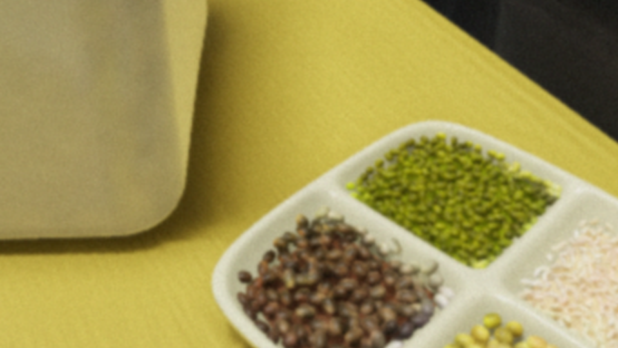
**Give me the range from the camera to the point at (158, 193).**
It's 37.8 centimeters away.

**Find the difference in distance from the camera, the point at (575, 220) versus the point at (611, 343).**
The gap is 5.0 centimeters.

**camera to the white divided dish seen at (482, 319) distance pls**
About 34.0 centimeters.

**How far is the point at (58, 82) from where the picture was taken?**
Depth: 33.1 centimeters.

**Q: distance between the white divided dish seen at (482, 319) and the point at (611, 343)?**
I'd say 4.8 centimeters.

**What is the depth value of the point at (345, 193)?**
The depth is 38.9 centimeters.

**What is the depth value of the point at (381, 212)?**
Somewhere near 38.8 centimeters.

